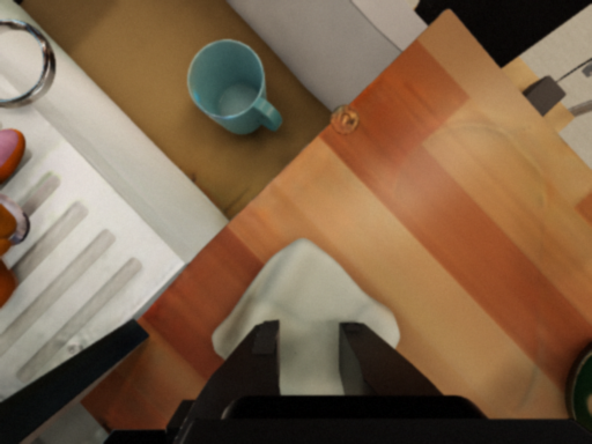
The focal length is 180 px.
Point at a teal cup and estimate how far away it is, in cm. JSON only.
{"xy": [238, 83], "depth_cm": 17.6}
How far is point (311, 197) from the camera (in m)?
0.085
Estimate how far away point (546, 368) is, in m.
0.086
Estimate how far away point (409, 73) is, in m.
0.082
